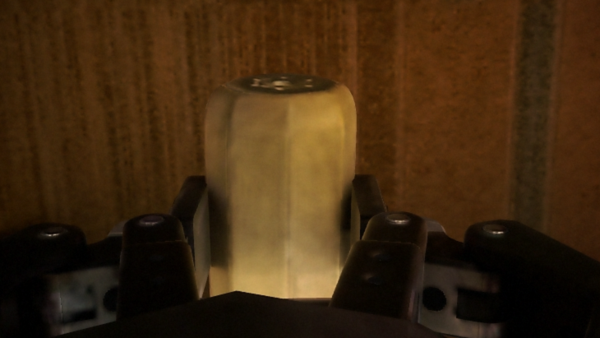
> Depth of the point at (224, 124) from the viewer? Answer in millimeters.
166 millimeters
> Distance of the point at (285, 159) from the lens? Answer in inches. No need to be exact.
6 inches
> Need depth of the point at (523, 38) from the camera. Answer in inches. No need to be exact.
39 inches
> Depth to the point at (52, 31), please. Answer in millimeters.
997 millimeters
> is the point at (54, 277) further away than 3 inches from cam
yes
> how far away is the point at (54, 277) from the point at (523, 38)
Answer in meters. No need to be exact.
0.93 meters
